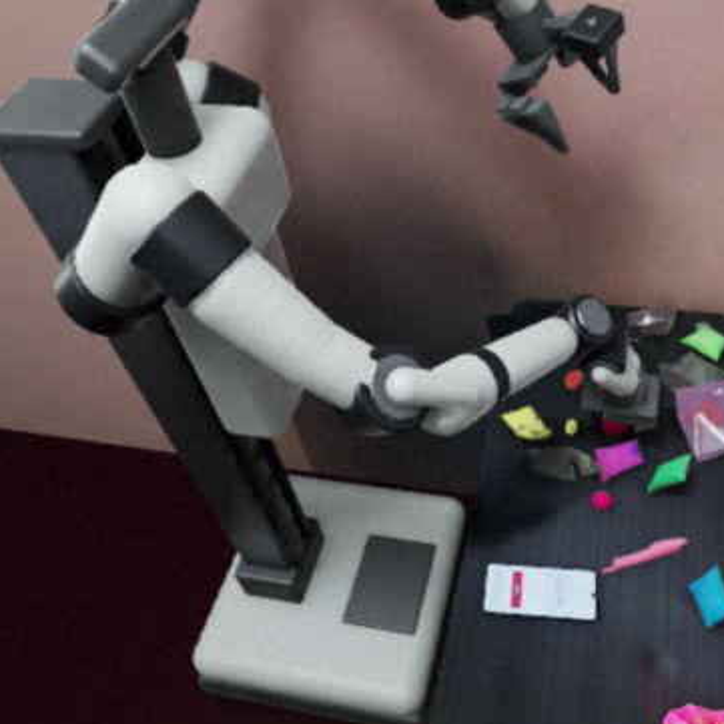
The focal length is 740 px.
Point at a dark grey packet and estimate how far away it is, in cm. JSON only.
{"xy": [690, 368], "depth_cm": 116.1}
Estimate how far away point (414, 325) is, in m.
1.441
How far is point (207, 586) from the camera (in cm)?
176.6
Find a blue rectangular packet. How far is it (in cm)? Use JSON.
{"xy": [708, 586], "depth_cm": 90.5}
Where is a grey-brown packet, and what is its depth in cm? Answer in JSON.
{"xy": [538, 462], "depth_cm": 106.0}
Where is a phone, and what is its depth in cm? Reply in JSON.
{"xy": [562, 588], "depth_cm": 94.6}
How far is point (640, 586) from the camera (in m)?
0.949
